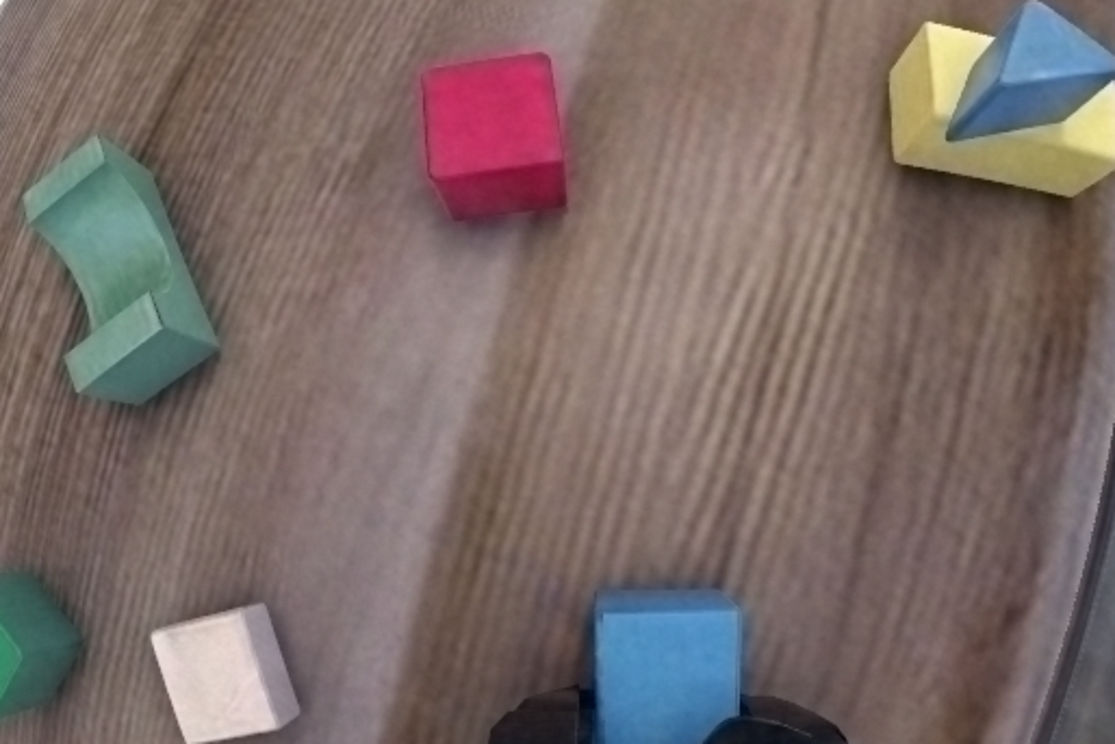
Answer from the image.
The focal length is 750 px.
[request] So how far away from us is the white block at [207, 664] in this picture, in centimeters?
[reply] I'd estimate 15.5 cm.
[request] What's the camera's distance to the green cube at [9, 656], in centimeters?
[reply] It's roughly 14.0 cm from the lens.
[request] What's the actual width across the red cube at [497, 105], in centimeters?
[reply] Just about 3.0 cm.
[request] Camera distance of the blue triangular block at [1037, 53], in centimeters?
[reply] 13.0 cm.
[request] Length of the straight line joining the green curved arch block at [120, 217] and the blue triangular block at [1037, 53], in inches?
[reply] Around 8.9 in, point to point.
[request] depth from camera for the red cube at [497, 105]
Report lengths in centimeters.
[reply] It's about 15.8 cm away.
